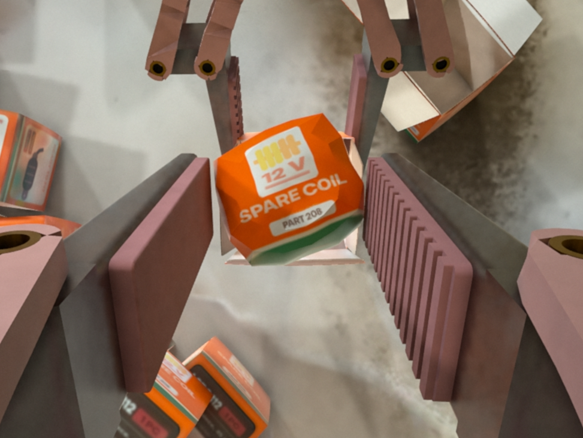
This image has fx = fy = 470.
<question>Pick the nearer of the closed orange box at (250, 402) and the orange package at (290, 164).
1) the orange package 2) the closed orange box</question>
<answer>1</answer>
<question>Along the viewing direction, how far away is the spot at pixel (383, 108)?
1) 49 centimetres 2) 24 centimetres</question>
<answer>2</answer>
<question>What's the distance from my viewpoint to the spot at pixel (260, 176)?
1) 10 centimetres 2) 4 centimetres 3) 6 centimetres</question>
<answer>1</answer>
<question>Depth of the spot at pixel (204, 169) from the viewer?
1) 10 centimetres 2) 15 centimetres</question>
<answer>1</answer>
